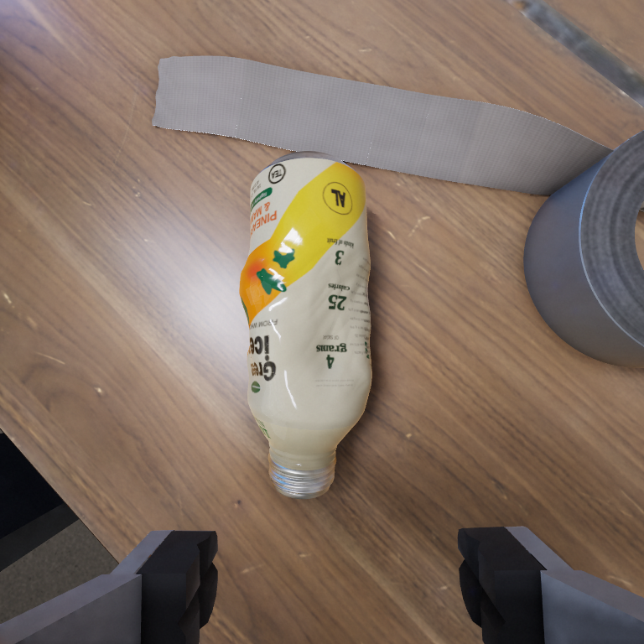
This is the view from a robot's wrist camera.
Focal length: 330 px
From the tips of the fingers, how far is it to the grey duct tape at [561, 272]? Tell me briefly.
The grey duct tape at [561, 272] is 0.187 meters away.
How much lateral travel brings the tool tip in line with the bottle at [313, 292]? Tell me briefly.
0.009 meters left.
In gripper coordinates, how is the spot at pixel [453, 44] offset from the fingertips? Tell me briefly.
That's 0.087 meters right, 0.265 meters up and 0.138 meters forward.
gripper to the spot at pixel [80, 411]: go left or go right? Tell me briefly.
Left, that's it.
